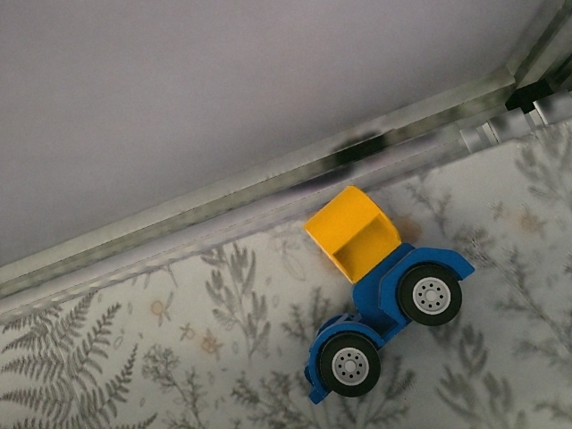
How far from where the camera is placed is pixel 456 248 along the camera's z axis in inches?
9.37

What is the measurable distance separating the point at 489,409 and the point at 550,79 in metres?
0.23

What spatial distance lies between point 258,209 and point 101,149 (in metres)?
0.10

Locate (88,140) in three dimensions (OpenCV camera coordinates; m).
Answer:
(-0.104, -0.039, 0.215)

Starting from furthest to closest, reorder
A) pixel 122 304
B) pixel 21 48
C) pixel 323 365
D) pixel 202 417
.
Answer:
pixel 122 304 > pixel 202 417 > pixel 323 365 > pixel 21 48

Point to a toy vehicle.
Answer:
(433, 288)

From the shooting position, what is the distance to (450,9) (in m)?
0.21

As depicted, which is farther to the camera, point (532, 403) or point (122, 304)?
point (122, 304)

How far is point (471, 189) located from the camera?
0.24 metres

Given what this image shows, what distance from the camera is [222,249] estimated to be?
0.859ft

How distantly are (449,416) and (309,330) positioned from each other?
88 mm

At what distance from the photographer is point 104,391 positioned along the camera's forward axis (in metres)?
0.26

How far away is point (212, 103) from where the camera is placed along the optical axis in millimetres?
220

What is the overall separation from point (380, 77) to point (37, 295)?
0.28 meters

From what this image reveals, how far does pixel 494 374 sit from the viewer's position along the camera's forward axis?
0.22m

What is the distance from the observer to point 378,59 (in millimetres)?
234

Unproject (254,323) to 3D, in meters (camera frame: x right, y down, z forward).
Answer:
(-0.019, 0.067, 0.249)

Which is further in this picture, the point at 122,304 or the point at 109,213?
the point at 109,213
